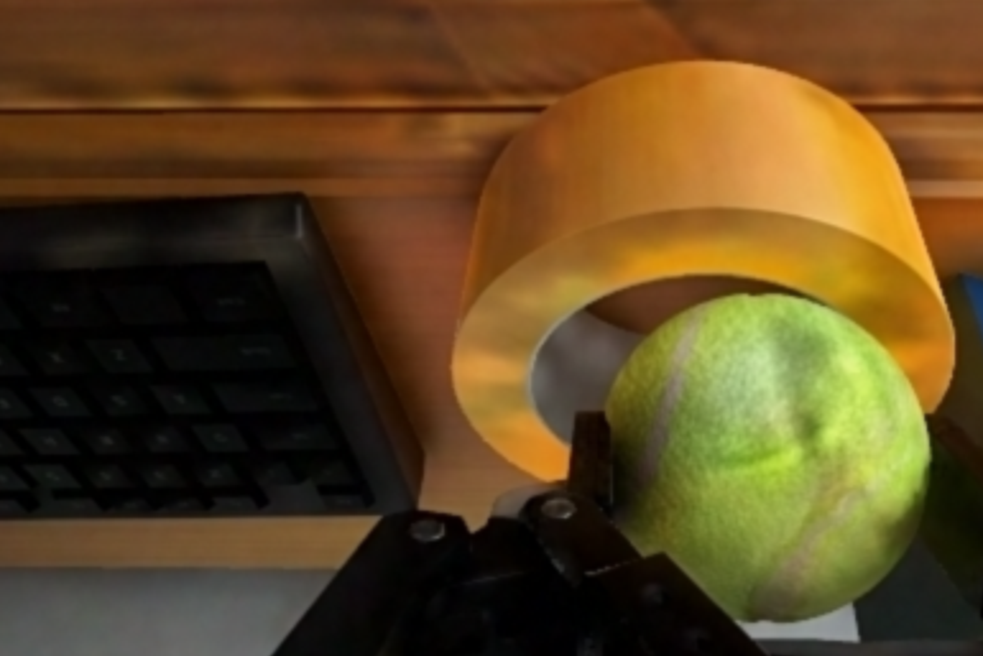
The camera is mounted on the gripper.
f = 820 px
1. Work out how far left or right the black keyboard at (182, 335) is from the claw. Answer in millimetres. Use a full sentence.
The side offset from the fingertips to the black keyboard at (182, 335) works out to 145 mm left.
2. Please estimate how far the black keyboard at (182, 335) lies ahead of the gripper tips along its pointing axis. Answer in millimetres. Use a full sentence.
Depth-wise, along the approach, the black keyboard at (182, 335) lies in front of the fingers by 55 mm.
